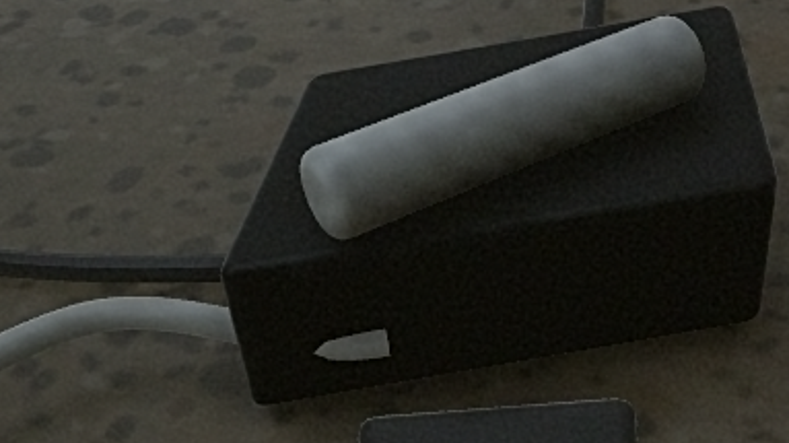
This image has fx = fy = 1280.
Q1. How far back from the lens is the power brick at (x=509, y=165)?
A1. around 9.1 inches

